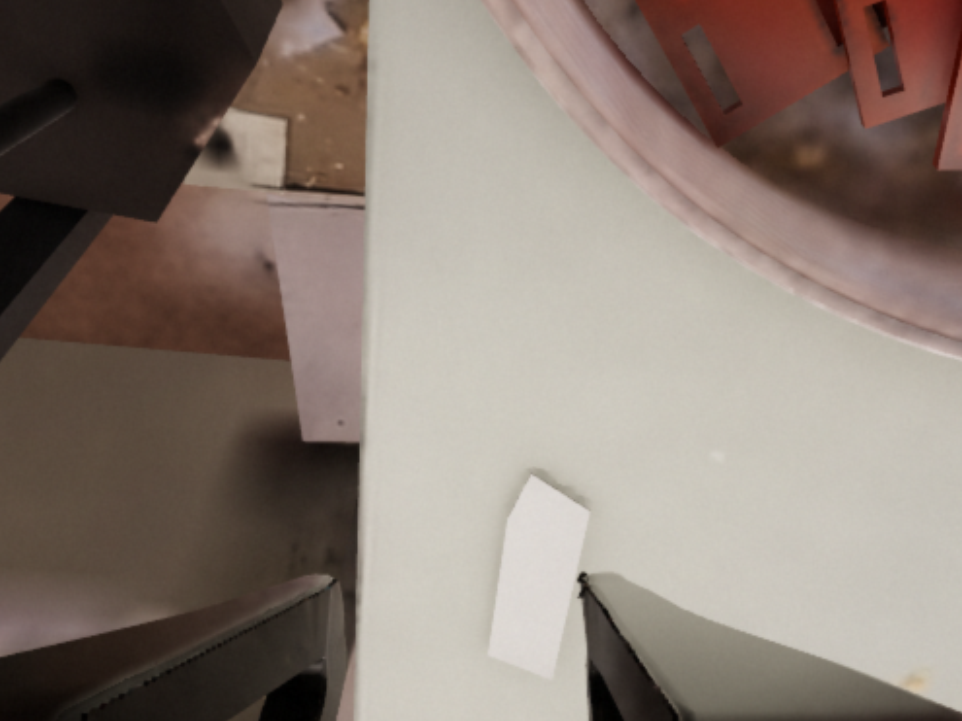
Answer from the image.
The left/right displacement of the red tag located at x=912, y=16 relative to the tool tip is 61 millimeters to the right.
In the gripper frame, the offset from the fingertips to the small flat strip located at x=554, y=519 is 13 millimeters to the right, 15 millimeters down and 64 millimeters forward.
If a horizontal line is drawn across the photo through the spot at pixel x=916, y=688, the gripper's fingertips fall above it.
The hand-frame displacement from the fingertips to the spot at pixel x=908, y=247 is 68 millimeters to the right, 45 millimeters up and 33 millimeters forward.
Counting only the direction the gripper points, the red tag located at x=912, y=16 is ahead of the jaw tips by 22 millimeters.
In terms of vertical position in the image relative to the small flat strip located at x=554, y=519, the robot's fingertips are further down.
